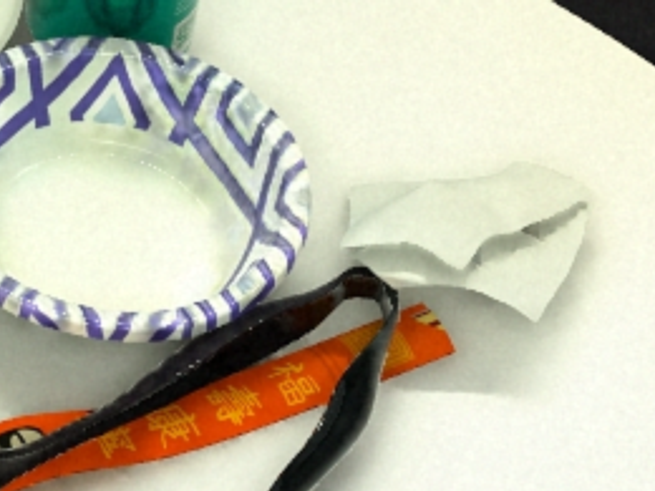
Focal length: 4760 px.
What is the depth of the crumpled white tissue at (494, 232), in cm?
182.6
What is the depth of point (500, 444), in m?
1.792
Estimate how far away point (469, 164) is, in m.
1.878
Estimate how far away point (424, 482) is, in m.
1.773
